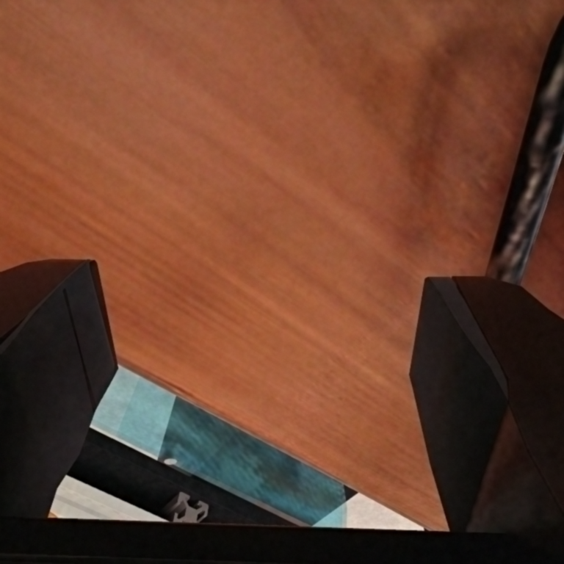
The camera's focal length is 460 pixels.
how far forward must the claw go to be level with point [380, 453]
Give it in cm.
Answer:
Approximately 7.1 centimetres.
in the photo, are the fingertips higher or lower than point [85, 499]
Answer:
The fingertips are higher in the photo.
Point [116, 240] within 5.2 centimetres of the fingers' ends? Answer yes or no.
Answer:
No
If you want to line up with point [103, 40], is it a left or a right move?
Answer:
Confirmed: left.
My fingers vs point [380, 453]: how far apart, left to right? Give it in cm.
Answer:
For point [380, 453]: 4.5 centimetres to the right.
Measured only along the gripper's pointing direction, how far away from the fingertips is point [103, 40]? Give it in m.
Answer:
0.070 metres in the pointing direction.
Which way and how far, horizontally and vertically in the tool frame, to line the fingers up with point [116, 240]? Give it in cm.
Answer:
It's 4.9 centimetres to the left and 1.5 centimetres down.
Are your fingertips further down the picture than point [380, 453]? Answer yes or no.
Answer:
No.
